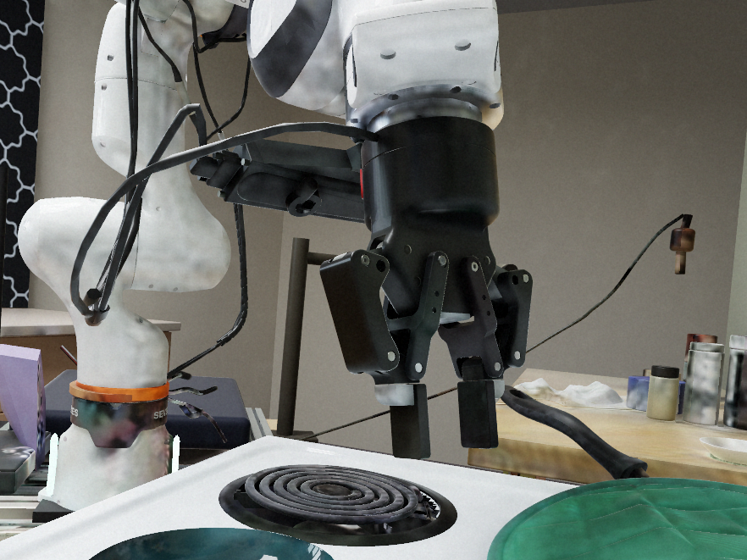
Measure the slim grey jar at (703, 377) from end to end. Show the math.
Actual span ≈ 13.8 cm
Edges: (699, 424), (707, 343)
Span in pixels = √((707 − 699)² + (424 − 343)²) = 81 px
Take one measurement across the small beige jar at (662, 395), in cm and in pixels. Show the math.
Actual span ≈ 9.3 cm
Edges: (660, 420), (665, 366)
Span in pixels = √((665 − 660)² + (420 − 366)²) = 54 px
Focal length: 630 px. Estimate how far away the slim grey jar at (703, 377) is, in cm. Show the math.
Depth = focal length × actual span ÷ span in pixels = 630 × 13.8 ÷ 81 = 107.3 cm
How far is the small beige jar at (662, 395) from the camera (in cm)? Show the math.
Depth = focal length × actual span ÷ span in pixels = 630 × 9.3 ÷ 54 = 108.5 cm
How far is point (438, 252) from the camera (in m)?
0.323
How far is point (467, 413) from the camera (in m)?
0.353
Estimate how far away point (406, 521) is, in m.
0.518
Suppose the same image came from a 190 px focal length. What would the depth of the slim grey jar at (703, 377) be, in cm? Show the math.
Depth = focal length × actual span ÷ span in pixels = 190 × 13.8 ÷ 81 = 32.4 cm
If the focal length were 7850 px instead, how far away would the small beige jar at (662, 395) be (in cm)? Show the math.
Depth = focal length × actual span ÷ span in pixels = 7850 × 9.3 ÷ 54 = 1351.9 cm
